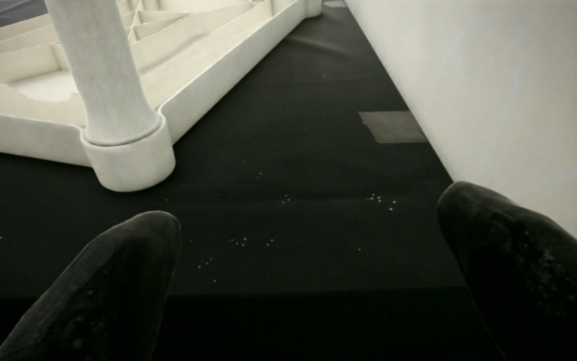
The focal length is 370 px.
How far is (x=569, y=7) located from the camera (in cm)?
16.5

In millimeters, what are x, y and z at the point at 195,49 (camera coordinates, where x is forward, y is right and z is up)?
(443, -111, 157)

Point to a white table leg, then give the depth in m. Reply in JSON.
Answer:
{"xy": [105, 36], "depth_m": 0.222}

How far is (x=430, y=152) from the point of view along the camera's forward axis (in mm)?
305

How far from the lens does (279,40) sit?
555 millimetres

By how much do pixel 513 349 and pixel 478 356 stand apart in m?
0.14

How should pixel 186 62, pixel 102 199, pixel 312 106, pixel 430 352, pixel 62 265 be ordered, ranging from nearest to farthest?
1. pixel 430 352
2. pixel 62 265
3. pixel 102 199
4. pixel 312 106
5. pixel 186 62

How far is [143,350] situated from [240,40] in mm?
545

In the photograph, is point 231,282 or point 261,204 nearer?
point 231,282

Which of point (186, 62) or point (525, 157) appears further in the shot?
point (186, 62)

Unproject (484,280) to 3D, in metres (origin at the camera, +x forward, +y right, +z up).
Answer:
(0.083, 0.044, -0.022)

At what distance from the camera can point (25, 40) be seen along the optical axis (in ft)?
1.68

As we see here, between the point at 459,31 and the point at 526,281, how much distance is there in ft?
0.83

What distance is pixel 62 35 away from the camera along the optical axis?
218 mm

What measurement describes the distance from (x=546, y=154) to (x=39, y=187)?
33.5cm

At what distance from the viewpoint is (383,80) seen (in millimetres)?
432

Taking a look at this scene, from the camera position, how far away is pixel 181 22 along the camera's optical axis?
1.793ft

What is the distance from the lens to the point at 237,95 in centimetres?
41.2
